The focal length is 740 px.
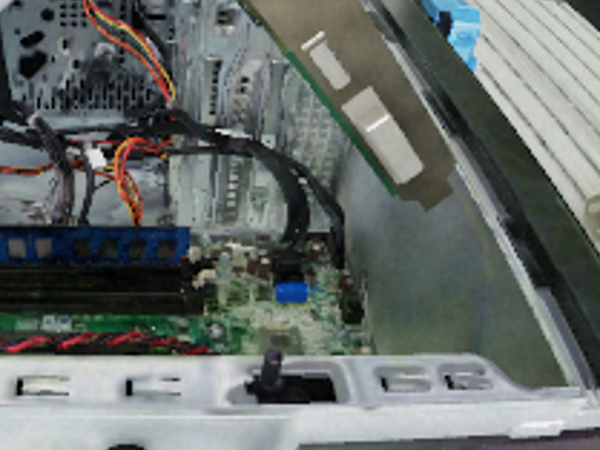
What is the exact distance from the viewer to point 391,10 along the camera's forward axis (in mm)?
325

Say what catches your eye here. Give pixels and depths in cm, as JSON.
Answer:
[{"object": "memory module", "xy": [124, 242], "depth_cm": 37.5}]

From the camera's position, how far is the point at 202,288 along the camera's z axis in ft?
1.202

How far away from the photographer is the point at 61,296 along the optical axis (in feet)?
1.183

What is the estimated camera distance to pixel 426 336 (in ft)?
1.049

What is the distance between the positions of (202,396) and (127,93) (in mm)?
421

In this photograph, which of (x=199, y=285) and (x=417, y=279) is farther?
(x=199, y=285)

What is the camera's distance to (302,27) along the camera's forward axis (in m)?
0.157

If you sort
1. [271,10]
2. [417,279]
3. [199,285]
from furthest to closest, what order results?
1. [199,285]
2. [417,279]
3. [271,10]

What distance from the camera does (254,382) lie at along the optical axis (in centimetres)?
15.0

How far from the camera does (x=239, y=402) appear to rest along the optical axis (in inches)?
5.55

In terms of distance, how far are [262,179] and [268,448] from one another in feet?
1.178

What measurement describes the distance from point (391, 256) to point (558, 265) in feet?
0.562

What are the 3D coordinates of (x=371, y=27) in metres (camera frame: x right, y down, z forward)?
(0.017, -0.045, 0.164)

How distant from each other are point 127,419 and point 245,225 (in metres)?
0.322

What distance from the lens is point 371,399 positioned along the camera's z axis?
0.148m

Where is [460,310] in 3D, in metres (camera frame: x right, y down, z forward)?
(0.065, 0.033, 0.289)
